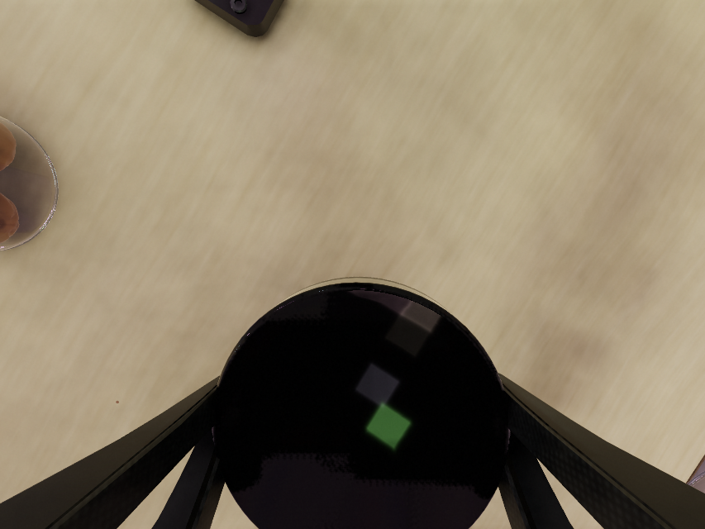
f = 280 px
Please report the distance between the lens and the spot at column 233, row 321.
a) 901 mm b) 201 mm c) 426 mm
b
Camera distance of the spot at column 324, row 374?
a) 21 mm b) 77 mm c) 40 mm
b
Distance of the spot at column 268, row 72 from the lens?
a) 188 mm b) 101 mm
a
How far into the scene is the spot at column 704, row 339, counting from the camera?
a) 250 mm b) 141 mm
a
Is the spot at column 558, row 221 out past 100 mm from the camera?
a) No b) Yes
b
What's the distance to the spot at column 168, row 340 from the camera position?
a) 518 mm b) 320 mm c) 197 mm d) 838 mm
c
Checking: how far is the spot at column 216, row 107 from my camera right now?
a) 278 mm b) 84 mm c) 125 mm d) 186 mm
d
